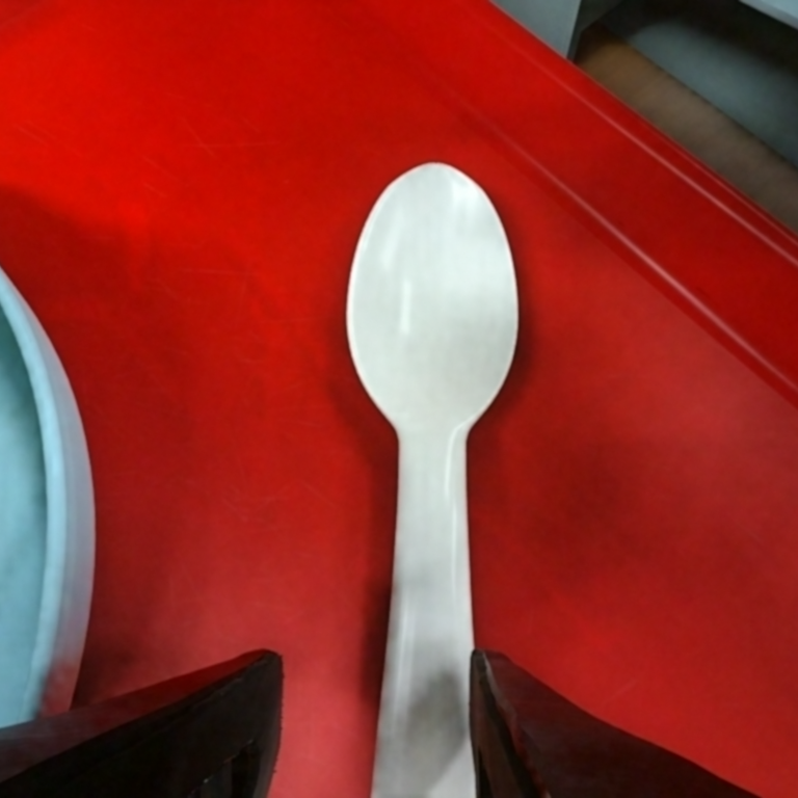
Operator: To get the white spoon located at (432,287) straight ahead of the gripper, up or down in its camera view?
Robot: Up
Operator: With 5cm more along my pointing direction, would I still be short of the white spoon?
Robot: Nope
Operator: How much do the fingers need to go left or right to get in line with the white spoon?
Robot: Right 0.7cm
Operator: Is pixel (89,29) positioned to the left or right of the gripper in this frame?
Robot: Left
Operator: how far is pixel (58,262) away from the gripper tips
Robot: 11.4cm
Operator: How far is pixel (364,256) from the end effector fingertips?
Robot: 7.7cm
Operator: i need the depth for pixel (89,29)
Robot: 13.2cm
